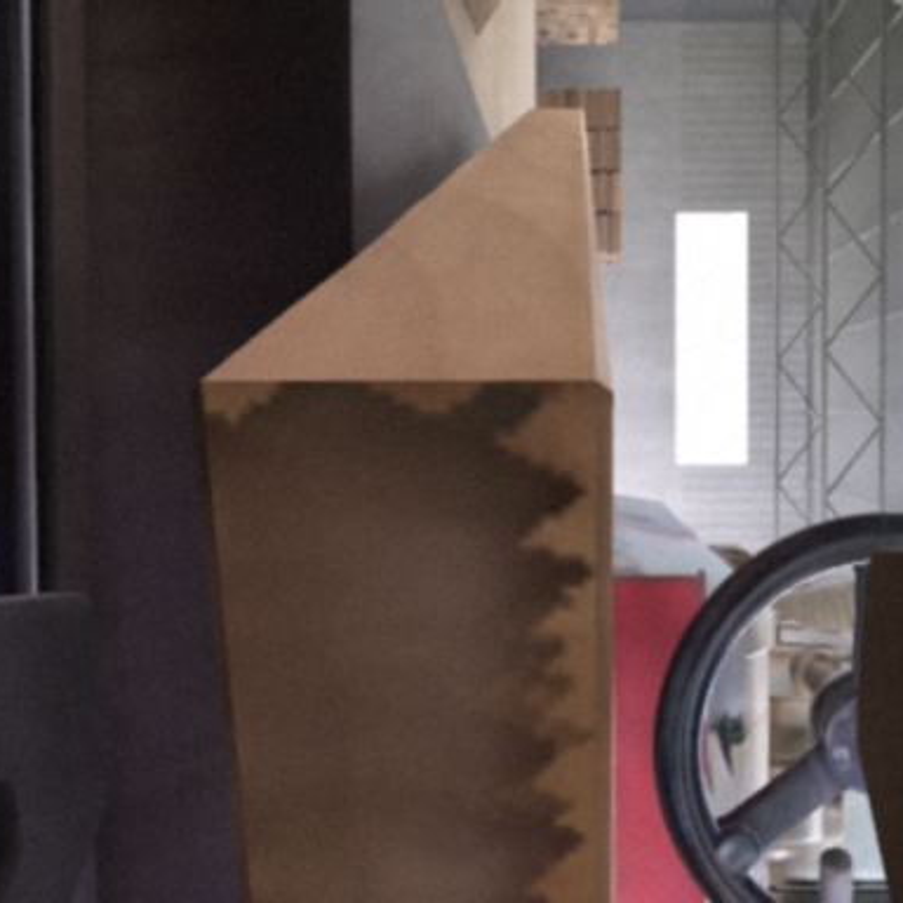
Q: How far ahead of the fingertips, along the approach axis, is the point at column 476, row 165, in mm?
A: 136 mm.
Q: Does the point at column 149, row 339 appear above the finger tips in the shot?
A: Yes.
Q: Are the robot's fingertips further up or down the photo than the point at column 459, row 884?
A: Up.
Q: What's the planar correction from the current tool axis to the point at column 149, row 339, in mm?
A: Left by 73 mm / down by 13 mm.
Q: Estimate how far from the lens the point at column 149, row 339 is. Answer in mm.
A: 248 mm.
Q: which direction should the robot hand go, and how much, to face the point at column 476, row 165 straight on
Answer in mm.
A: Left by 9 mm / up by 21 mm.
